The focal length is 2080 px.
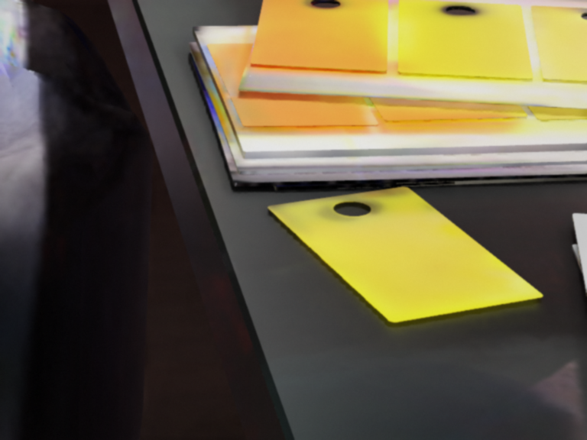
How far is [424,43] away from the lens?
701mm

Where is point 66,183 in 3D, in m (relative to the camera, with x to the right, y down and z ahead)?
(-0.113, -0.018, 1.032)

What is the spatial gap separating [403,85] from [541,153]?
0.058 meters

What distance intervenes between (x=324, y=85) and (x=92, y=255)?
410 mm

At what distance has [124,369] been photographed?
1.123m

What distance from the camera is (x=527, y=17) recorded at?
2.409 ft

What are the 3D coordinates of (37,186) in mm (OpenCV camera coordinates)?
(-126, -16, 1020)

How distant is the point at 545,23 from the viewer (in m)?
0.726

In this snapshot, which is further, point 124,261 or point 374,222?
point 124,261

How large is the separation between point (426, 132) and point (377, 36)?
0.266ft

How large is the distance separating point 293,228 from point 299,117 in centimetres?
7.3

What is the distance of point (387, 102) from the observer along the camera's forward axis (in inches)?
25.81

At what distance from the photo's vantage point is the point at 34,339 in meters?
1.041

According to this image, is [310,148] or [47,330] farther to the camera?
[47,330]

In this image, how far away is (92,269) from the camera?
105.4 cm

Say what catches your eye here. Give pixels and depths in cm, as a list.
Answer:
- yellow rectangular sheet (410,271): 55.2 cm

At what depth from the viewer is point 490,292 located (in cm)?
54.2
